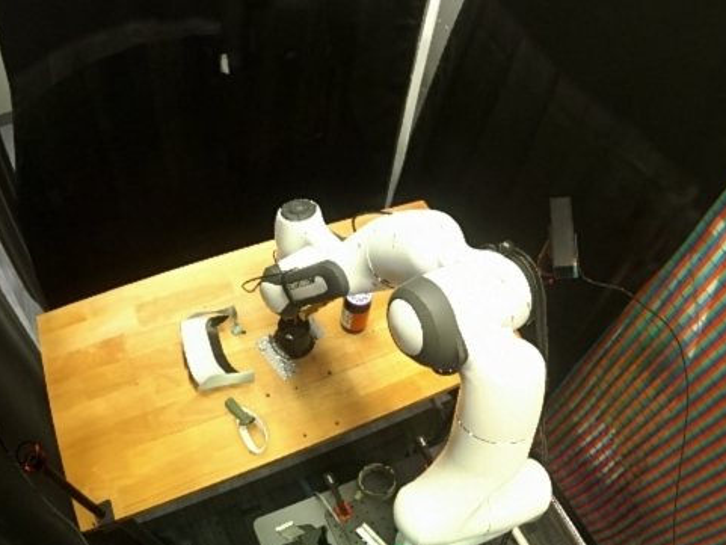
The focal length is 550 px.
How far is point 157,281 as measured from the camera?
55.49 inches

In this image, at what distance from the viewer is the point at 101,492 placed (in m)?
1.046

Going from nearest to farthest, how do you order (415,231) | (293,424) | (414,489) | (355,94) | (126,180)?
(415,231), (414,489), (293,424), (126,180), (355,94)

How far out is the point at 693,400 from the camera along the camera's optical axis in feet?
3.916

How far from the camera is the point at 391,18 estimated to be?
55.30 inches

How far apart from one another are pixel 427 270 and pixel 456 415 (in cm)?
19.0

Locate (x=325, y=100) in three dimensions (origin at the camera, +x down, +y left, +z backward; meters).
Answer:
(-0.508, 0.118, -1.575)

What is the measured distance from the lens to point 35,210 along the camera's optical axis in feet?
4.322

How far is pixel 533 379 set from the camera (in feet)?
1.987

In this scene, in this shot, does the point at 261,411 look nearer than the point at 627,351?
Yes

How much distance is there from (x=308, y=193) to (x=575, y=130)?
950 mm

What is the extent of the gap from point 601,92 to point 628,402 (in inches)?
35.22

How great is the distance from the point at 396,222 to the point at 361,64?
3.185 ft

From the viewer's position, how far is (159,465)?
110.6cm

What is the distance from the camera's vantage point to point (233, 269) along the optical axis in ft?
4.801

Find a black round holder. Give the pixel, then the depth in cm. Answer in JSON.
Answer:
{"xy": [284, 346], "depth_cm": 130.6}

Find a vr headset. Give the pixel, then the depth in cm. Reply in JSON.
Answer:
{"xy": [198, 347], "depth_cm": 121.1}

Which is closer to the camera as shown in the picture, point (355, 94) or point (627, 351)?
point (627, 351)

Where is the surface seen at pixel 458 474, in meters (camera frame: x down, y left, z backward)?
(0.270, -0.124, -0.690)
